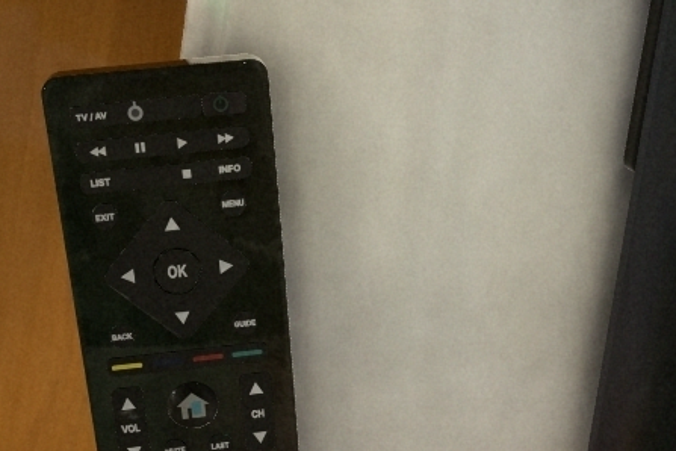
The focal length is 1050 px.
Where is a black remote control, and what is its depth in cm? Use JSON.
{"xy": [156, 338], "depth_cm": 27.4}
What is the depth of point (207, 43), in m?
0.278
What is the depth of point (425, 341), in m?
0.311
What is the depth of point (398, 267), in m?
0.302
